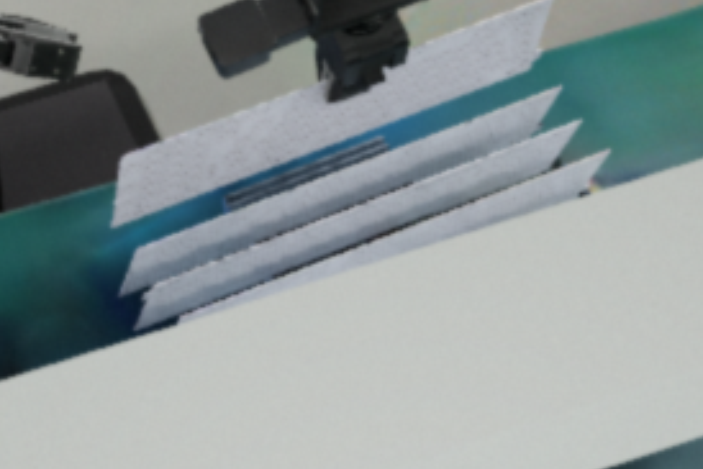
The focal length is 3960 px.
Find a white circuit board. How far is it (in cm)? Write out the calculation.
Pixel: (481, 62)
Opposite edges: (115, 192), (543, 30)
Size in pixels = sqrt((543 - 115)**2 + (192 - 30)**2) = 458 px
True size ~ 37.3 cm
Distance = focal length * true size / size in pixels = 3960 * 37.3 / 458 = 322.5 cm
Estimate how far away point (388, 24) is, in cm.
297.0
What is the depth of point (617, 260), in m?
1.316
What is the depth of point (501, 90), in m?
3.338
